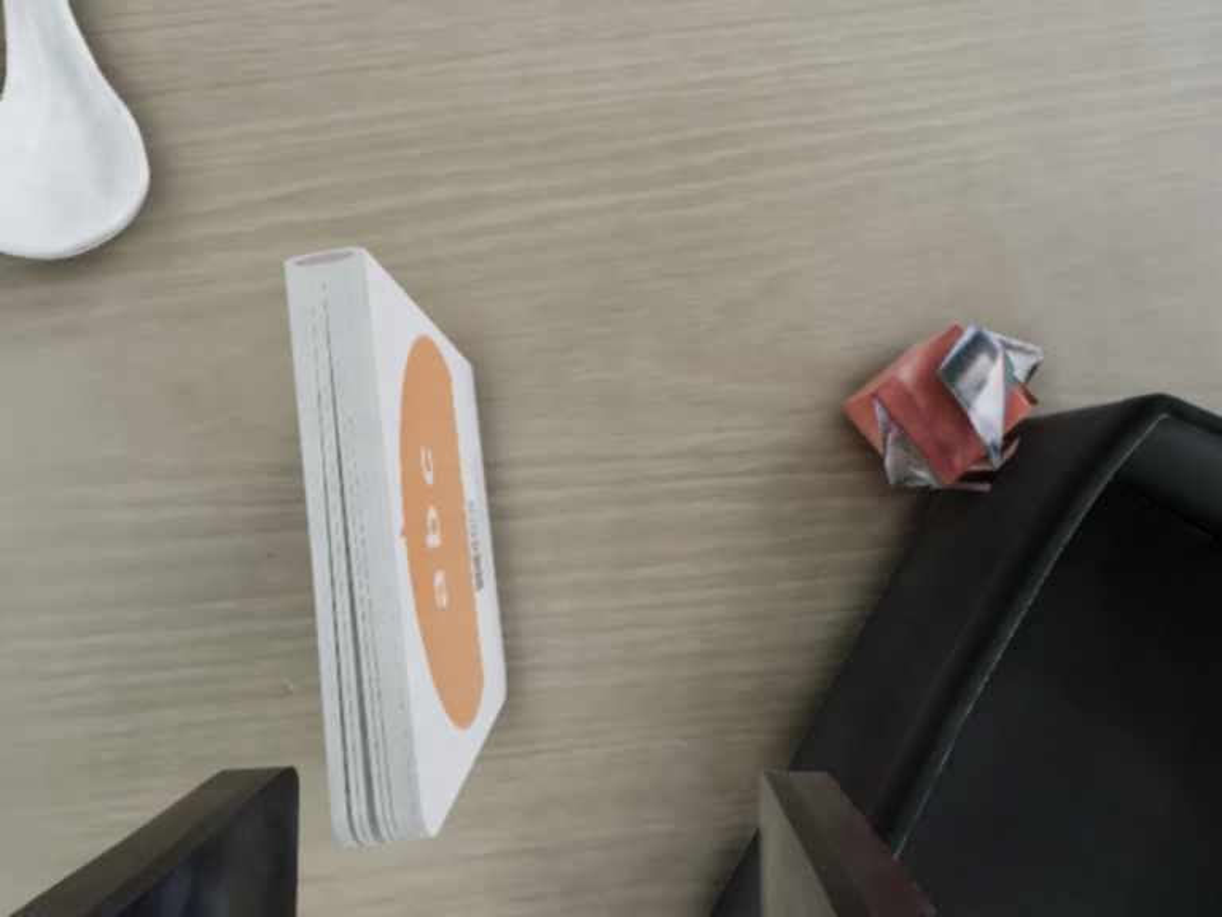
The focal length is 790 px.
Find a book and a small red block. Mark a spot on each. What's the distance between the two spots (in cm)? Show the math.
Book: at (373, 411), depth: about 11.8 cm
Small red block: at (923, 421), depth: about 19.2 cm
Difference in the image plane: about 11.1 cm
Depth difference = 19.2 - 11.8 = 7.4 cm
Straight-line distance = sqrt(difference in the image plane^2 + depth difference^2) = sqrt(11.1^2 + 7.4^2) = 13.3 cm
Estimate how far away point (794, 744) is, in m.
0.215
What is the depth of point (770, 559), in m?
0.218
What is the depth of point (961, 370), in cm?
18.4
